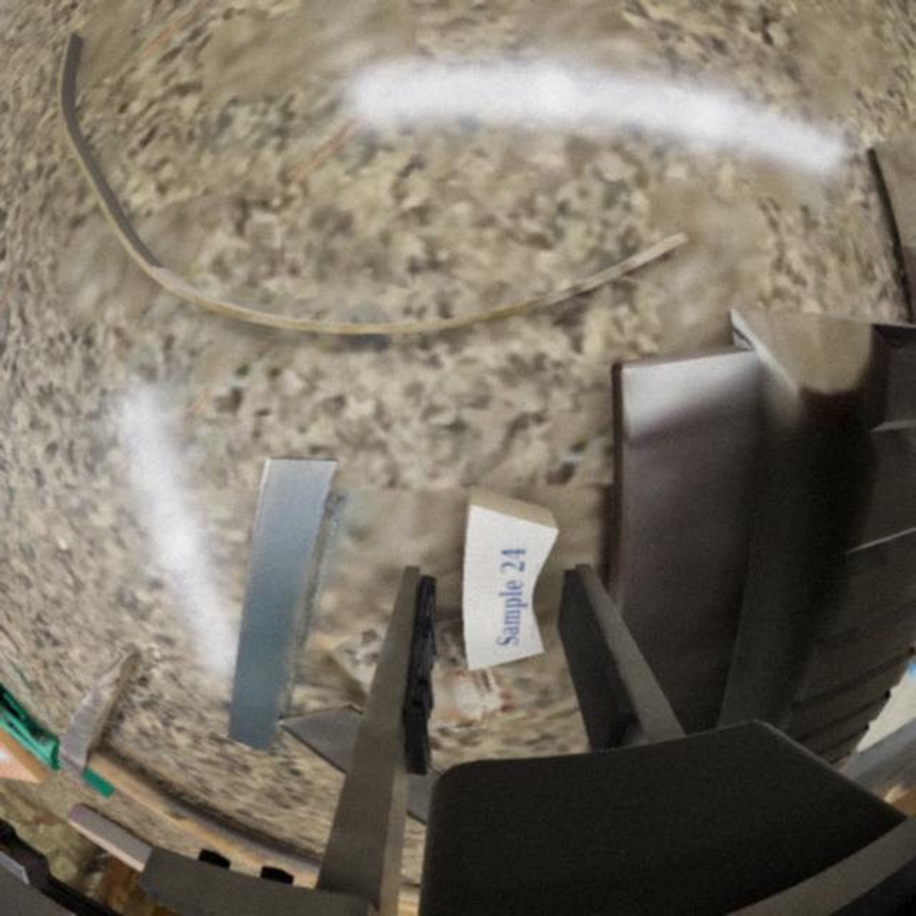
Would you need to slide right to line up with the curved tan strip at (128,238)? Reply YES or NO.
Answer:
NO
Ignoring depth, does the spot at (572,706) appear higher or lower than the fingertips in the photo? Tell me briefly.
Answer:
In the photo, the spot at (572,706) appears lower than the fingertips.
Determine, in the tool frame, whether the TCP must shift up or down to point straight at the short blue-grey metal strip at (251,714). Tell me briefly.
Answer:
Move the gripper down.
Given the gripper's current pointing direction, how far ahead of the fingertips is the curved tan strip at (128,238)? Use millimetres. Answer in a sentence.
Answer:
In the pointing direction, the distance still to close between the jaws and the curved tan strip at (128,238) is 9mm.
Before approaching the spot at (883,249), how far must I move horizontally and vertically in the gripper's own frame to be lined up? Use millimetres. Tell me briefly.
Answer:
It's 132mm right and 107mm up in the gripper's frame.
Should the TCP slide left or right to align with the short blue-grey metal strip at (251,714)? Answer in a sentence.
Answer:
To line up with the short blue-grey metal strip at (251,714), the gripper must shift left.
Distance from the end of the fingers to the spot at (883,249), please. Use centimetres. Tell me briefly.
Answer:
Measured from the fingertips, the spot at (883,249) is 17.1cm away.
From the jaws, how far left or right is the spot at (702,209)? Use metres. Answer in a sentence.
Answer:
To line the gripper up with the spot at (702,209), it needs to move 0.053m right.
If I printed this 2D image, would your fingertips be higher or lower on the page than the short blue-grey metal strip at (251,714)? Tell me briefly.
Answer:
In the 2D image, the fingertips appear higher than the short blue-grey metal strip at (251,714).
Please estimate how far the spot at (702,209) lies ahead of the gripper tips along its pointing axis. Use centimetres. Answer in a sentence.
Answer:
In the gripper's forward direction, the gap from the tips to the spot at (702,209) measures 1.5cm.
